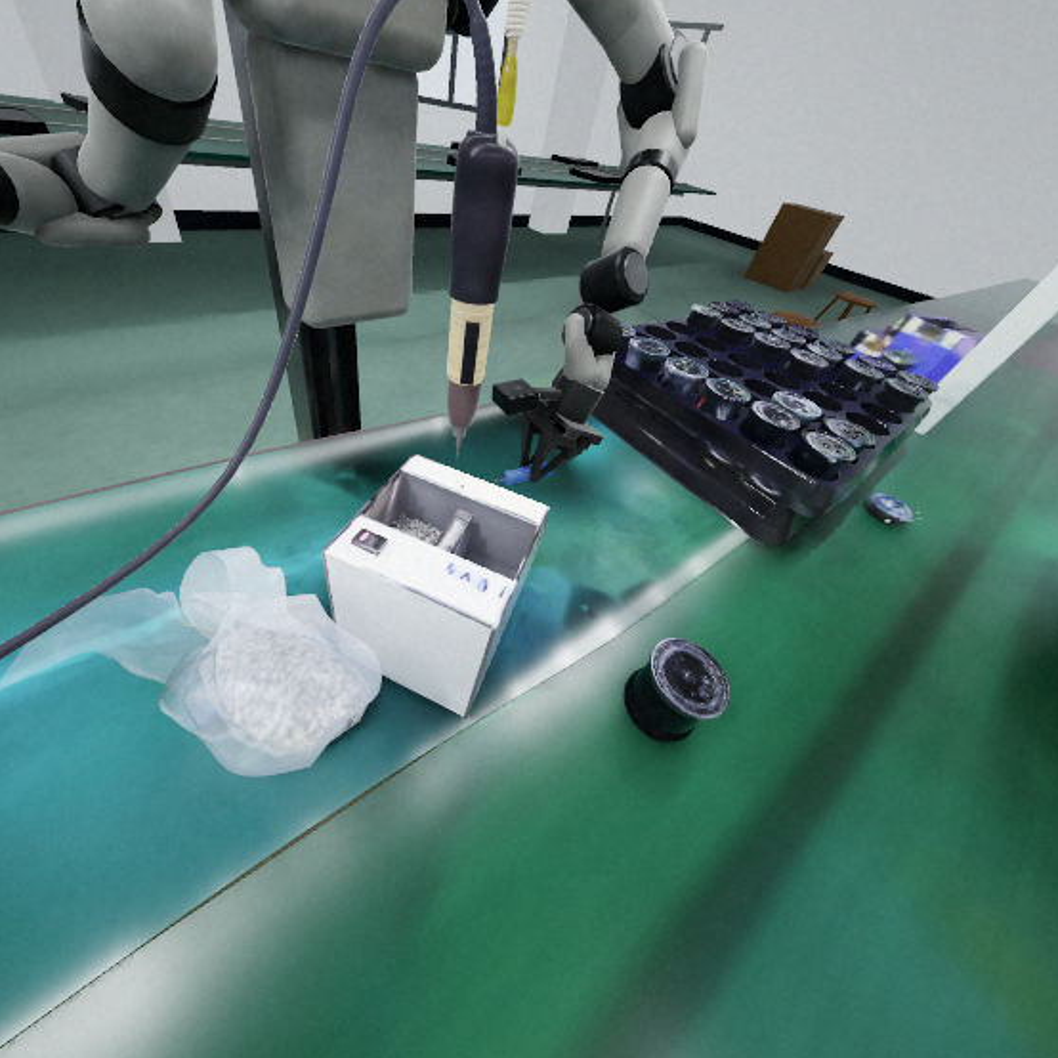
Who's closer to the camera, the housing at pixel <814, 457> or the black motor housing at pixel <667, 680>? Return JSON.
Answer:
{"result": "black motor housing"}
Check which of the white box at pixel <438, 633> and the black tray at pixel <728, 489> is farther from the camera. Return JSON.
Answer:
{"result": "black tray"}
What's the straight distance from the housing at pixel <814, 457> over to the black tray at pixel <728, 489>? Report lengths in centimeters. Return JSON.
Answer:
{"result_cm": 11.7}
